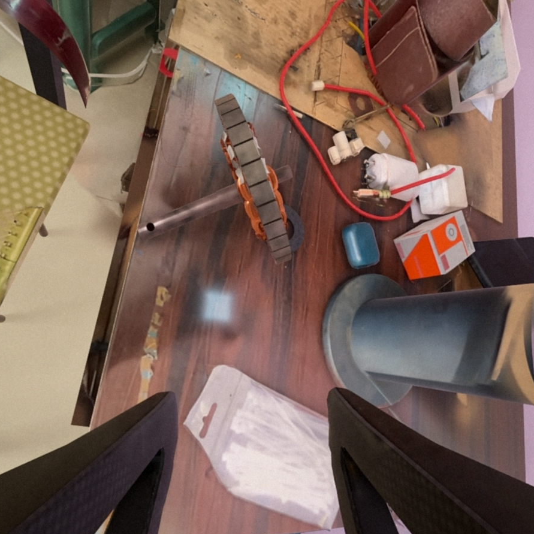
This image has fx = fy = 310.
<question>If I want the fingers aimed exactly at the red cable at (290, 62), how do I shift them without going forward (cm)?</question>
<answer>right 4.4 cm / up 19.0 cm</answer>
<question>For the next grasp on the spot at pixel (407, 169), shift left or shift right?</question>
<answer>right</answer>
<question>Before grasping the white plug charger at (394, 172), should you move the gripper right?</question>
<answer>yes</answer>
